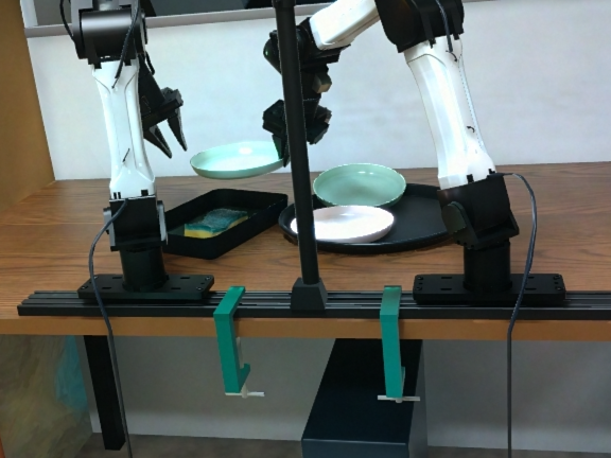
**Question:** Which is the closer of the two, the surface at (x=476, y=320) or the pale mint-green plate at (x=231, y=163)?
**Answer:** The surface at (x=476, y=320).

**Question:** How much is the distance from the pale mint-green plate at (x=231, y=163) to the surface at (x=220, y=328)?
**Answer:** 0.45m.

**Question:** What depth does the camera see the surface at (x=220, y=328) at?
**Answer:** 1.16m.

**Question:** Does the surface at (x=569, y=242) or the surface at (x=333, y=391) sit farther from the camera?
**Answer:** The surface at (x=333, y=391).

